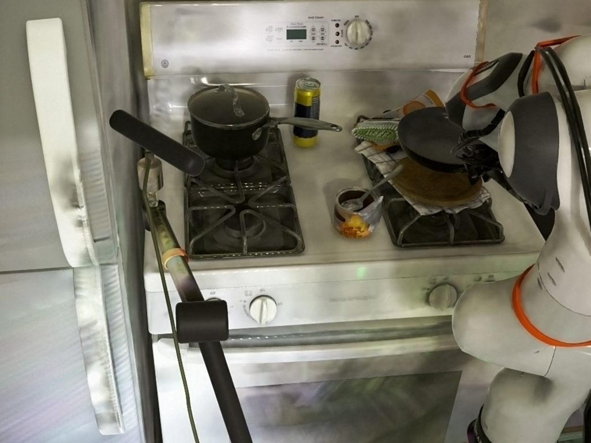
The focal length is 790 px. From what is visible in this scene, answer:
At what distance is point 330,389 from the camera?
1.604 m

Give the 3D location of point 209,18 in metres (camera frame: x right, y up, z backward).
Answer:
(-0.184, 0.432, -1.688)

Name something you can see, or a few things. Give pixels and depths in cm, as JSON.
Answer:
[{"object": "burner knob", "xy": [437, 293], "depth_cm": 148.0}, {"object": "grate", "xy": [220, 220], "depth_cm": 148.3}, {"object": "can", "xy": [310, 91], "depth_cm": 166.7}, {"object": "glass lid", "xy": [213, 110], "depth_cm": 160.2}, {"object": "dark grey saucepan", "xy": [224, 138], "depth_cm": 159.2}]

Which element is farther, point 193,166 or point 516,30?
point 516,30

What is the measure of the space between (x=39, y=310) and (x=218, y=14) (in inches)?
29.68

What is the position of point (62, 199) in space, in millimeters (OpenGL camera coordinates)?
(-322, 30, -1096)

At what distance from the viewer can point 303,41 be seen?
173.6 cm

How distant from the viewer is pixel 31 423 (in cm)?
144.5

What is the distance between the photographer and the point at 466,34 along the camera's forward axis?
1.776 meters

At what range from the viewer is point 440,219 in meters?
1.567

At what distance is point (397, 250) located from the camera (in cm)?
149.2

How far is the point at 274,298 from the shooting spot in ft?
4.752

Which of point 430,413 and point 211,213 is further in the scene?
point 430,413

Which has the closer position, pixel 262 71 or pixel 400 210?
pixel 400 210

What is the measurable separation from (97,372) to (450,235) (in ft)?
2.249

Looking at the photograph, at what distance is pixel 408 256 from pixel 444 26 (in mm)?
590

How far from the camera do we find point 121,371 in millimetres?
1399

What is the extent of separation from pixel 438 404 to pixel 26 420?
0.827 meters
